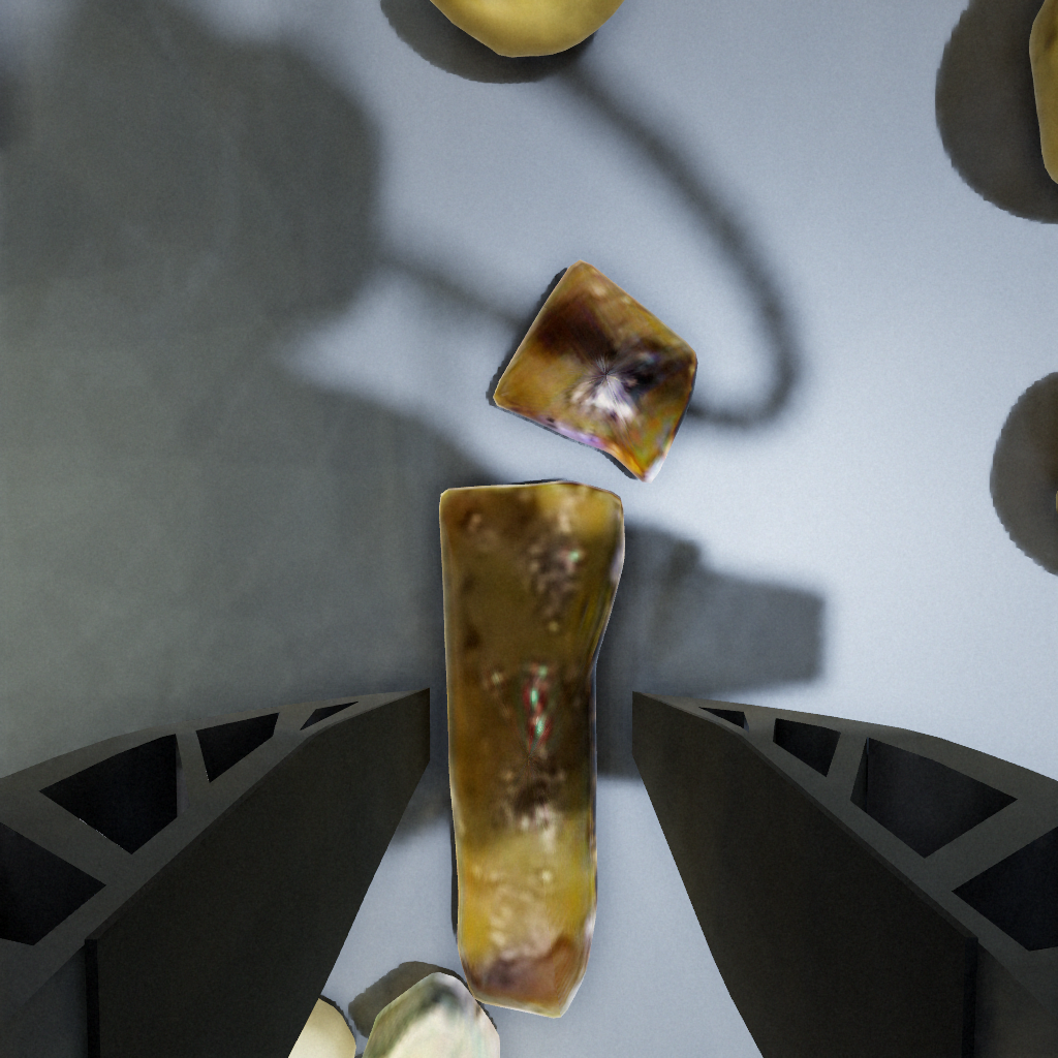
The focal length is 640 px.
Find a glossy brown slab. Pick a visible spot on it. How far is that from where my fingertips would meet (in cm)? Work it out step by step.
Where the fingertips would meet: pixel (529, 761), depth ≈ 10.2 cm
Glossy brown slab: pixel (526, 654), depth ≈ 9.4 cm
Ahead = object depth - fingertip depth = 9.4 - 10.2 = -0.8 cm
Right of the fingertips ≈ -0.1 cm
Down from the fingertips ≈ -1.9 cm
Straight-line distance = sqrt(ahead^2 + right^2 + down^2) = sqrt((-0.8)^2 + (-0.1)^2 + (-1.9)^2) = 2.1 cm
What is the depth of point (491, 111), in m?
0.099
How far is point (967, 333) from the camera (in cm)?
10.1
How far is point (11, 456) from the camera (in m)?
0.104
